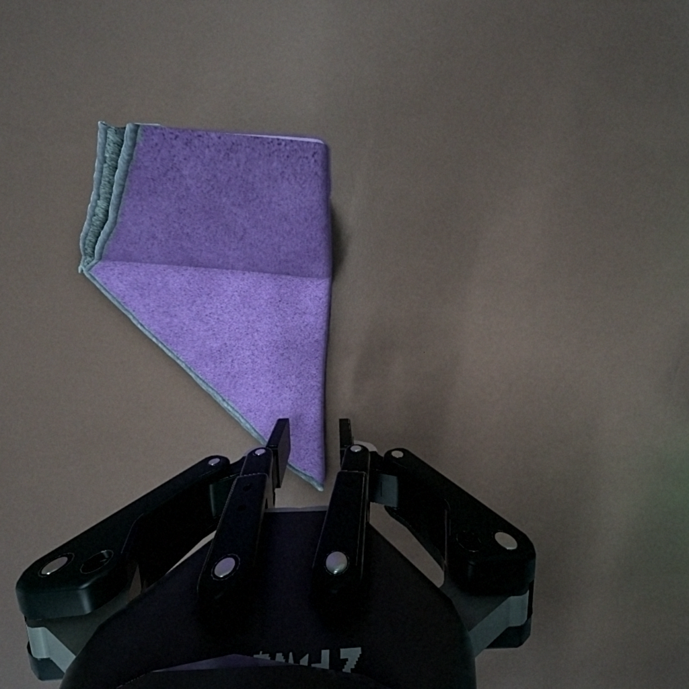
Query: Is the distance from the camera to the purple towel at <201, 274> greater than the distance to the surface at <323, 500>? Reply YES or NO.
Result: NO
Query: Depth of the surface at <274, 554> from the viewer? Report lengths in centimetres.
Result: about 6.8 centimetres
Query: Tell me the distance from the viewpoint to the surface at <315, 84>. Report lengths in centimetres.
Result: about 16.4 centimetres
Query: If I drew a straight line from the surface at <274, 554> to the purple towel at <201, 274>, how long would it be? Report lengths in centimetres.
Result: about 16.3 centimetres
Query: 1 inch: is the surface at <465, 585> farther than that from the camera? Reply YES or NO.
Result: YES
